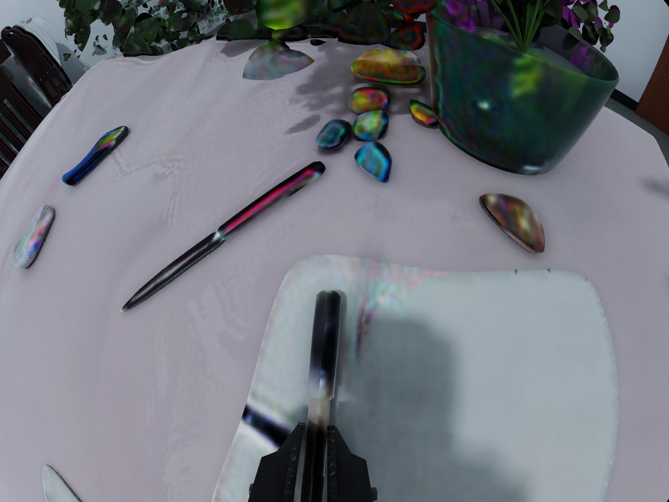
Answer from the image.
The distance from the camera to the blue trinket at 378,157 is 218 millimetres.
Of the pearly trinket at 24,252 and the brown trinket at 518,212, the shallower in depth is the brown trinket.
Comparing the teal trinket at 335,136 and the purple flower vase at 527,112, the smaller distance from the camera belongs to the purple flower vase.
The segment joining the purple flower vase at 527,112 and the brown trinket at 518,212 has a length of 71 millimetres.
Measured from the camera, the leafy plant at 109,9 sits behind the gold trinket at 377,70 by 93 millimetres.
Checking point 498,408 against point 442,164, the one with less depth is point 498,408.
